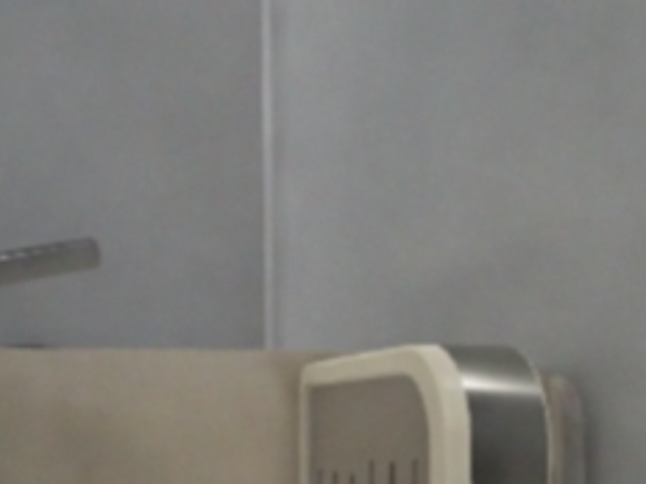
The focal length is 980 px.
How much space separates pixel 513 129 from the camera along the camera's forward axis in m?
0.29

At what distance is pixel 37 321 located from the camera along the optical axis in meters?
0.48

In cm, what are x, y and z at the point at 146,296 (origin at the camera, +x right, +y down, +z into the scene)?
(-8.2, 2.8, 49.8)

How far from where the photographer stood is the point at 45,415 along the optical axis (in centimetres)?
29.4

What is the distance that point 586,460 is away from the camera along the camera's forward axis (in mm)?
238

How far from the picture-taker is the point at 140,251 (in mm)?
502

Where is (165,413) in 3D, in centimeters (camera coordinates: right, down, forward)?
(-4.6, 5.3, 30.5)

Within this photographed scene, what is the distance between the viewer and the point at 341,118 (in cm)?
43.5

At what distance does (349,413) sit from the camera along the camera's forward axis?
10.94 inches

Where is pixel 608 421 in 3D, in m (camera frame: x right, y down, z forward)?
(0.071, 0.044, 0.231)

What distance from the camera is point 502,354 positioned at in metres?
0.23

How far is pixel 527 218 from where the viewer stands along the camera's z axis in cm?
27.8
